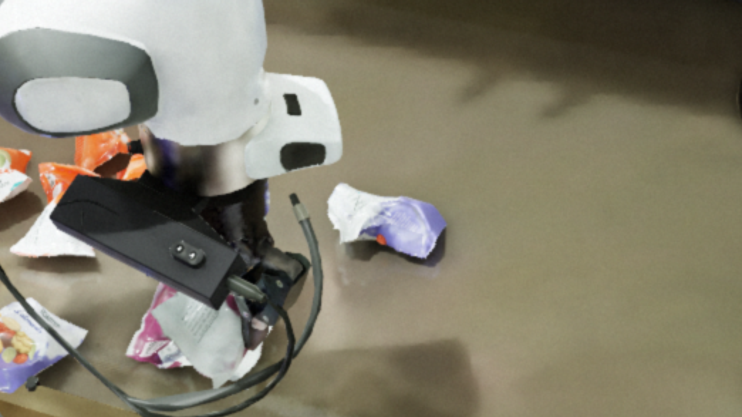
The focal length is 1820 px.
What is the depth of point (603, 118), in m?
1.578
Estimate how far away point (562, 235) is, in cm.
149.1
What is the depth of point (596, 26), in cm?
166.1
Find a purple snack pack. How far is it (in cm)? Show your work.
Location: (350, 209)
Opposite edges: (328, 210), (440, 233)
Apparent span = √((440 − 328)² + (233 − 210)²) = 114 px
True span ≈ 9.5 cm
Depth = focal length × true span / apparent span = 1820 × 9.5 / 114 = 151.7 cm
